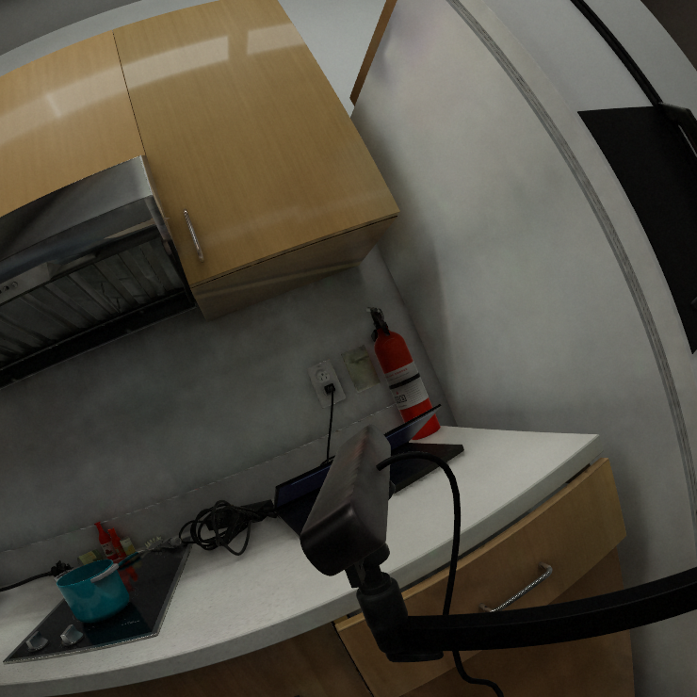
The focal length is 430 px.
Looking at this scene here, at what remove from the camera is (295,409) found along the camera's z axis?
1094 millimetres

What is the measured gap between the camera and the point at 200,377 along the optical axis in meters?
1.047

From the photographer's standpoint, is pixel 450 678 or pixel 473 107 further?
pixel 473 107

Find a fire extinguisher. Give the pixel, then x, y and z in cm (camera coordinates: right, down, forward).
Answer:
(388, 351), at (10.0, 0.9, 106.6)

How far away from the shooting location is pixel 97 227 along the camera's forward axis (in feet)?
1.706

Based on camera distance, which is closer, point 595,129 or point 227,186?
point 595,129

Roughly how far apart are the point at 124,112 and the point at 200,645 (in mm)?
987

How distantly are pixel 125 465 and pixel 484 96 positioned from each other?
1138 millimetres

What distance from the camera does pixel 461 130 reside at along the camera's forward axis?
2.180 ft

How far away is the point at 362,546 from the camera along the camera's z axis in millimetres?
184

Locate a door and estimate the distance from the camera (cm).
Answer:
(224, 132), 78.0 cm

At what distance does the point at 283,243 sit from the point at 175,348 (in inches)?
18.25

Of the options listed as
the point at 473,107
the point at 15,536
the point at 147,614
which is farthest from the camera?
the point at 15,536

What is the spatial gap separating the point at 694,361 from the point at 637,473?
23.4 centimetres

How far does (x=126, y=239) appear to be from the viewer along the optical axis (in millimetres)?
641

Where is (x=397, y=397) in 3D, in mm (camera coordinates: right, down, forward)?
(127, 126, 1078)

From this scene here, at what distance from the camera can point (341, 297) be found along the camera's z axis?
1.160 m

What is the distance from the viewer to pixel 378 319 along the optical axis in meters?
1.082

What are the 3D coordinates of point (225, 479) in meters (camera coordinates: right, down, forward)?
(-0.305, 0.336, 1.012)

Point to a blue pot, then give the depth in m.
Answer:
[82,591], 0.504 m
